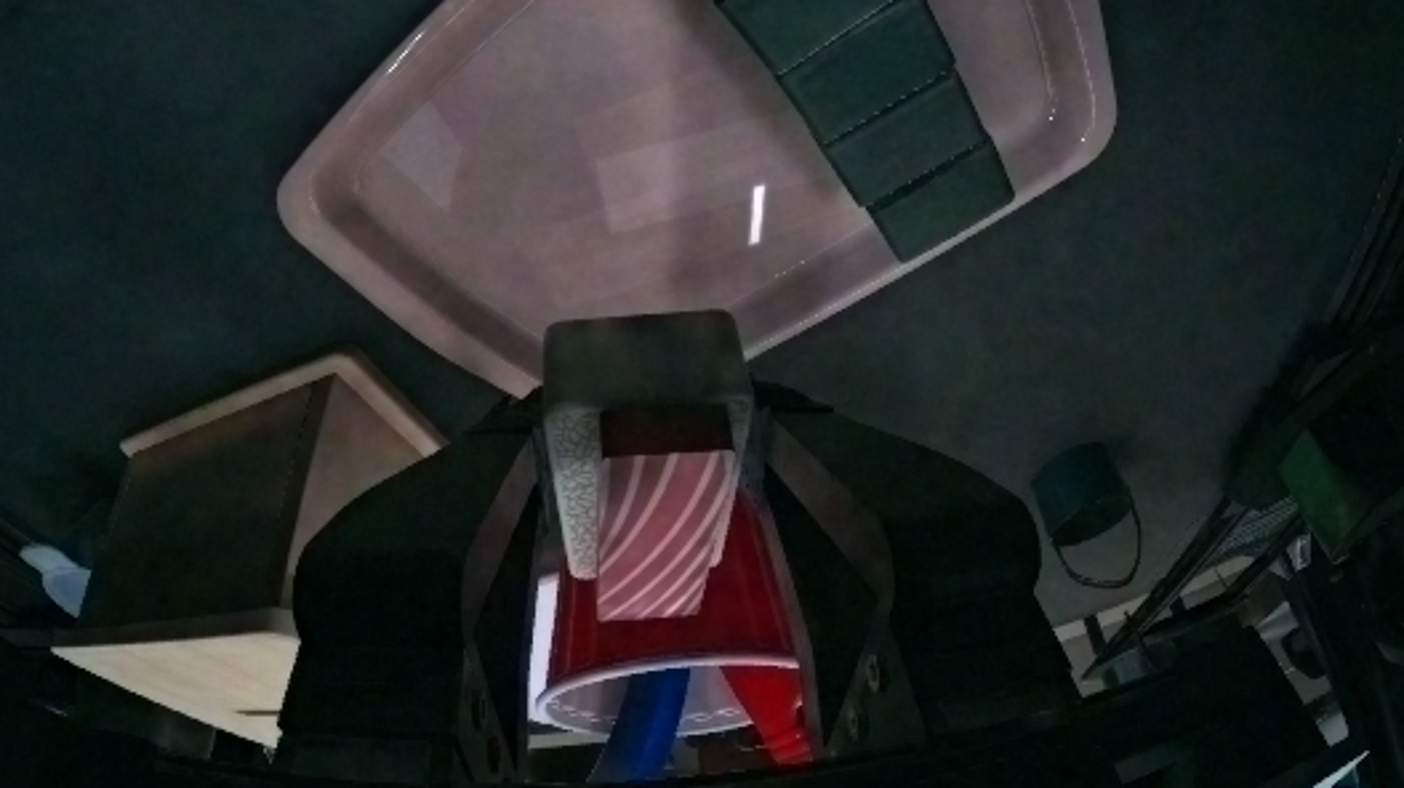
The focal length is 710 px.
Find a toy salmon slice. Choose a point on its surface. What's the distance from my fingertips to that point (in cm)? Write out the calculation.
Where the fingertips would meet: at (643, 394), depth ≈ 14.8 cm
Toy salmon slice: at (694, 453), depth ≈ 12.1 cm
Forward = object depth − fingertip depth = 12.1 − 14.8 = -2.7 cm
Right of the fingertips ≈ 0.8 cm
Down from the fingertips ≈ 0.9 cm
Total distance = √(forward² + right² + down²) = √((-2.7)² + 0.8² + 0.9²) = 3.0 cm
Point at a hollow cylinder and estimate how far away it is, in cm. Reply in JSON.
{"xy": [1085, 496], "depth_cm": 31.1}
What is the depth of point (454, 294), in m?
0.222
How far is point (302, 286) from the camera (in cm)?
22.1
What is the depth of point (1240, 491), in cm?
34.3
